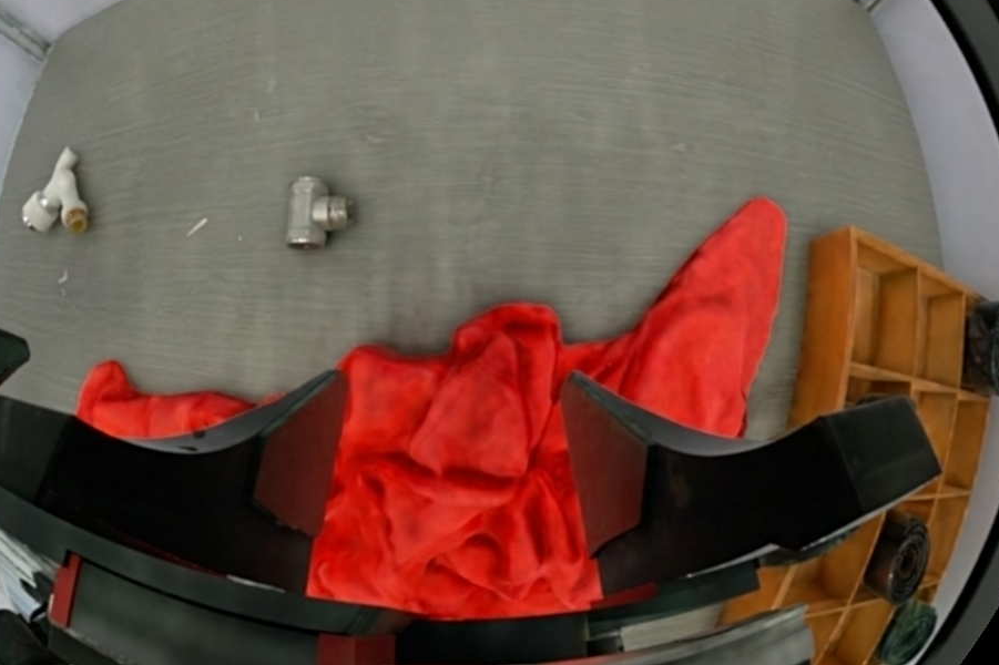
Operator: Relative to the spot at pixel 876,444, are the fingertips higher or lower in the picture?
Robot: Higher.
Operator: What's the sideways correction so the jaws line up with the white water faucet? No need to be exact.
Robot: 0.35 meters left.
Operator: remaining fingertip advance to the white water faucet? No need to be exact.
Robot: 0.16 meters.
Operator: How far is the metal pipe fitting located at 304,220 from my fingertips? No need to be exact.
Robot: 0.15 meters.
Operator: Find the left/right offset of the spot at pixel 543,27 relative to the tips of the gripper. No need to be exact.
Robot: 0.07 meters right.
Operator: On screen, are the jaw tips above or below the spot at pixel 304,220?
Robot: Below.
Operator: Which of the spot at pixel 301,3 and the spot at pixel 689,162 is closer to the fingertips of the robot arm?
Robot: The spot at pixel 689,162.
